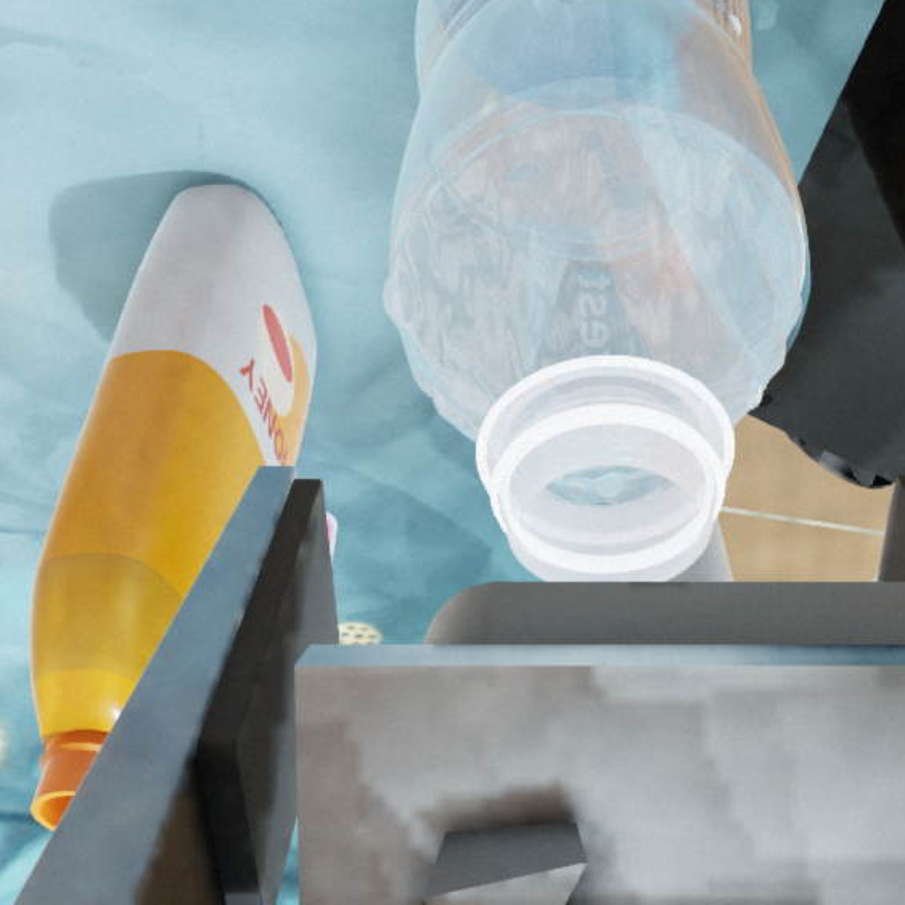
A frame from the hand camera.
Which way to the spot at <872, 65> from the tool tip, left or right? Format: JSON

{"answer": "right"}

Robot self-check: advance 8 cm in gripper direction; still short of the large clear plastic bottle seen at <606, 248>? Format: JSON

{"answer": false}

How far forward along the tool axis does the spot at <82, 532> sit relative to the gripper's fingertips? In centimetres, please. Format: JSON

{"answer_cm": 13.3}

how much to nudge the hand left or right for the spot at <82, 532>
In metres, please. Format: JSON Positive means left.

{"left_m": 0.123}

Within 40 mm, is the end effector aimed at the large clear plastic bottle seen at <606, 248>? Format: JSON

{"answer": true}

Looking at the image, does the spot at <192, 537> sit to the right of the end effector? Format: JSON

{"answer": false}

